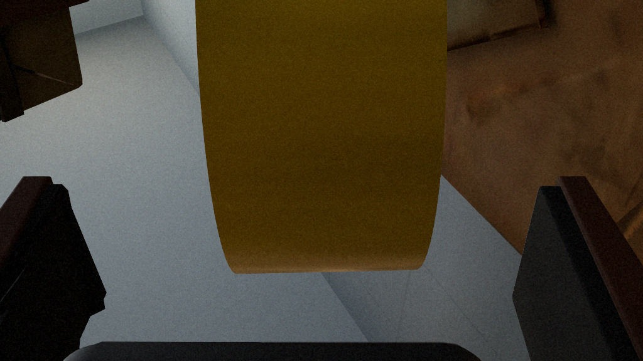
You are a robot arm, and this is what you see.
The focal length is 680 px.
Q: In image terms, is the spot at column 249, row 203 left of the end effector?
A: yes
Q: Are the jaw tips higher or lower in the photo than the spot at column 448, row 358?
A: higher
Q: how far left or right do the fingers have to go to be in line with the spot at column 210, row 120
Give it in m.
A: left by 0.018
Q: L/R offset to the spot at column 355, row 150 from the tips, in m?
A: right by 0.009
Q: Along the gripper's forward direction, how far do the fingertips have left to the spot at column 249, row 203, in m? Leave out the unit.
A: 0.022
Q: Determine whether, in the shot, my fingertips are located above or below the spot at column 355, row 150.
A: below
